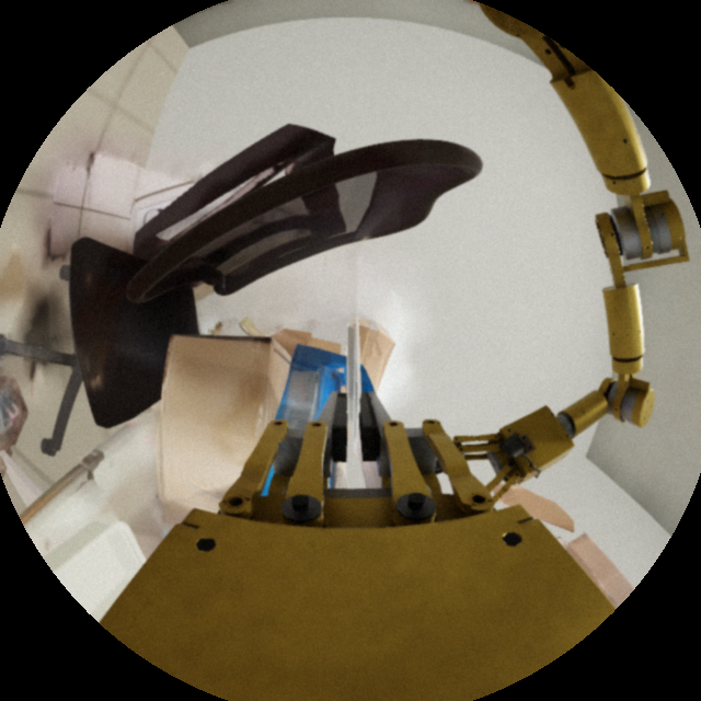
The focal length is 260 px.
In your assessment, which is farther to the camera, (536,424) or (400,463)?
(536,424)

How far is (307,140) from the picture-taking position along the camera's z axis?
0.844ft

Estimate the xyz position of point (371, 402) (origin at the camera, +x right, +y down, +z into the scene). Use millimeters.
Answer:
(14, 34, 164)

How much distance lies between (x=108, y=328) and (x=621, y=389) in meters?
0.97

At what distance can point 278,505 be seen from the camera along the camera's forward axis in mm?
62

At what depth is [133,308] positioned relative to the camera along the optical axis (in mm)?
455

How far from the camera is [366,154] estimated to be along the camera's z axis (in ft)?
0.77

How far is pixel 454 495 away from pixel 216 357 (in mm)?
323

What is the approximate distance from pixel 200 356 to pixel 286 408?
0.14 meters

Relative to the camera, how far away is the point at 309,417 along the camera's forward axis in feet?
1.16

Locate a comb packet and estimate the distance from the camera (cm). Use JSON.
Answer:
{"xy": [354, 380], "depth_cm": 17.0}

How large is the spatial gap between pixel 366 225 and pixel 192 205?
483mm

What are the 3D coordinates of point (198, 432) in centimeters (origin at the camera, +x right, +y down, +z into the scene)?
(-20.1, 10.8, 28.6)

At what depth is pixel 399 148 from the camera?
0.23 m

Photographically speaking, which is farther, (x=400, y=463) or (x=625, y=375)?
(x=625, y=375)

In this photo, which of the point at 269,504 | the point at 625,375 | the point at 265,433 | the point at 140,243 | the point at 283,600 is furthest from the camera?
the point at 140,243

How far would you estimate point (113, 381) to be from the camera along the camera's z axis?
1.284 feet

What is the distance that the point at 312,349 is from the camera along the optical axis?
0.48 m
